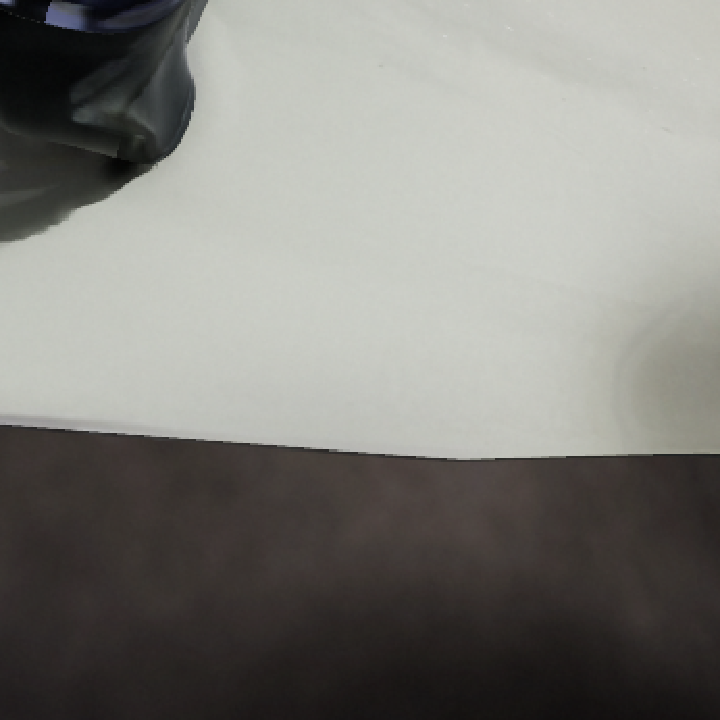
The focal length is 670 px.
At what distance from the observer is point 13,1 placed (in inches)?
4.75

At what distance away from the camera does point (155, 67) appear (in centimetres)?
16.7

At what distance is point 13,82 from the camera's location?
5.73 inches

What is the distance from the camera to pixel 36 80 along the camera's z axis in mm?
145

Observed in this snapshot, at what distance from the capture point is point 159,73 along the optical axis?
173 mm
